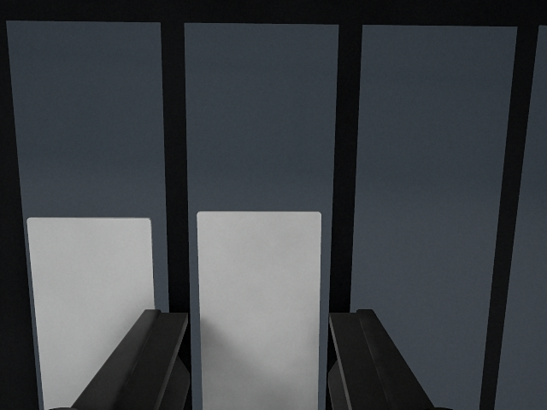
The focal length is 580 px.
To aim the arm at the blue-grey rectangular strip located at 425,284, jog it 47mm right and 17mm up.
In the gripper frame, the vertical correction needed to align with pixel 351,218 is 36mm up.
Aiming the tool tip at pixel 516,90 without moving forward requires 69mm right and 71mm up.
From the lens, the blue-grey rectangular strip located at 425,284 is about 165mm away.
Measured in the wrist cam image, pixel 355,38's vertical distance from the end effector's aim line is 84mm up.
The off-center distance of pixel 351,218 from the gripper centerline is 26mm right.
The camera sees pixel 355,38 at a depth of 152mm.
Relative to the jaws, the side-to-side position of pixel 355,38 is 26mm right.
